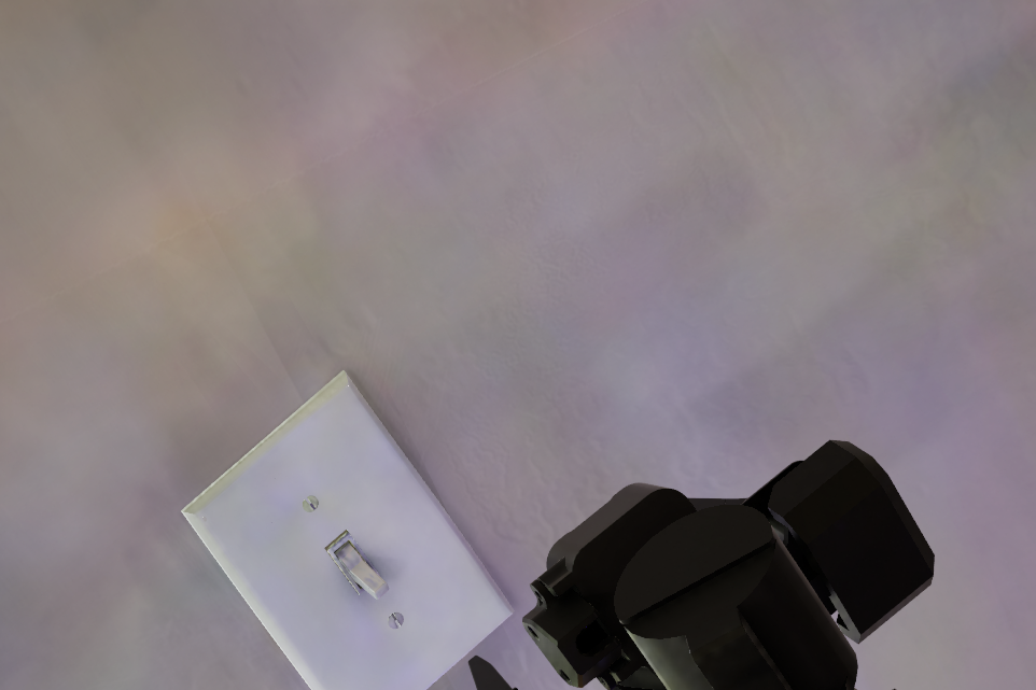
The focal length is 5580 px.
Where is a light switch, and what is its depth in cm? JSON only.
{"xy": [349, 456], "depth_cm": 205.7}
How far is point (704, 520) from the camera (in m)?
1.78
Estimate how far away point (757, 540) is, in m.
1.76
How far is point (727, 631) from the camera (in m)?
1.74
